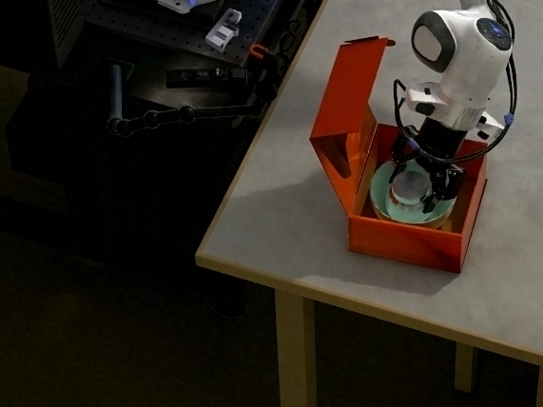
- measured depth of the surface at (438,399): 4.93 metres
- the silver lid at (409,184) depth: 4.19 metres
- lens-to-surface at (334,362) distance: 4.99 metres
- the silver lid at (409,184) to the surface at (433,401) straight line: 0.86 metres
